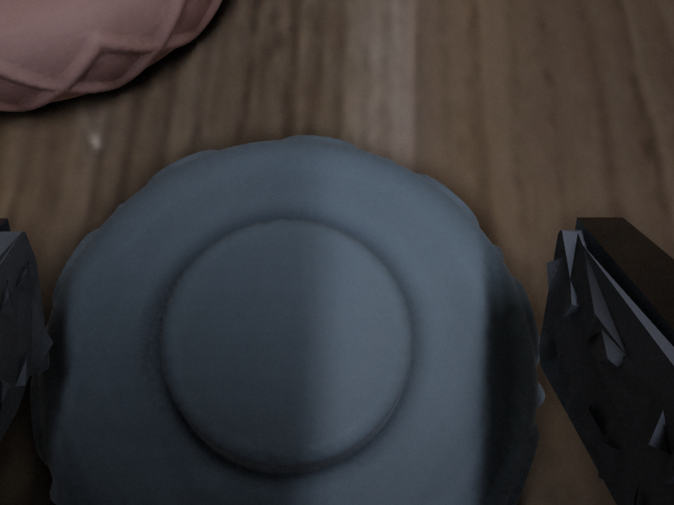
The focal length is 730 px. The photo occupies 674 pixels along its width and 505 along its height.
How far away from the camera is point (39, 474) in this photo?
0.306ft

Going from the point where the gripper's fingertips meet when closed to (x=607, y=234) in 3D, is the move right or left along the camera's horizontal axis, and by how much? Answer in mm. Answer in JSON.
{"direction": "right", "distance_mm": 28}

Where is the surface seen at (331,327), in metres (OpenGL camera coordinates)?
(-0.001, -0.008, -0.074)

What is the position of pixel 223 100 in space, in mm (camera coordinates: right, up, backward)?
(-18, 24, -113)

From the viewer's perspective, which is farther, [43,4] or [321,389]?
[43,4]

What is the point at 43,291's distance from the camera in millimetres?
102

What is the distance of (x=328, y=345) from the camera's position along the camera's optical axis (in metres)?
0.073

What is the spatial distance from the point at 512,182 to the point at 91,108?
0.065 metres

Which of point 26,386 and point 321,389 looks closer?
point 321,389

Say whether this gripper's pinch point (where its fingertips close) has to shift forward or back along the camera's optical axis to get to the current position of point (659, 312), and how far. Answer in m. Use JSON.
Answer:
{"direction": "back", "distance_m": 0.018}

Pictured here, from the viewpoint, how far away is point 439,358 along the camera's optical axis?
0.082 meters

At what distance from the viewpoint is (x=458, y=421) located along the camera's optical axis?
0.263 ft

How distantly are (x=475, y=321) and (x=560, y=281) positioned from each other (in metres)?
0.019

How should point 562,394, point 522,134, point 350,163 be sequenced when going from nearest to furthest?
1. point 562,394
2. point 350,163
3. point 522,134

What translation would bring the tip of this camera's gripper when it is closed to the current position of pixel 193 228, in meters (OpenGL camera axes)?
(-0.013, 0.007, -0.016)

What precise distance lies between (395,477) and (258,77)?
0.216 feet

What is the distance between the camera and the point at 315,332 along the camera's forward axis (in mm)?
73

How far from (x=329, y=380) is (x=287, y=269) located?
1.2 cm

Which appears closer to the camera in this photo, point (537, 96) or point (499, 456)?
point (499, 456)

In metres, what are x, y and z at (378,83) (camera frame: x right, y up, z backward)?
(0.006, 0.027, -0.115)

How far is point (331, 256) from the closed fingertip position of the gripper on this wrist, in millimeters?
8

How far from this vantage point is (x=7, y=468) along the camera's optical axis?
0.093m

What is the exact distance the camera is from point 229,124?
0.366 feet

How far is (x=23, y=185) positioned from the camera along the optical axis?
0.107 meters

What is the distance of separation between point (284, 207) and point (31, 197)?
0.140 ft

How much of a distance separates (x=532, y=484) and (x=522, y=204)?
40mm

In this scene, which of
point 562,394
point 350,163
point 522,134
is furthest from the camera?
point 522,134
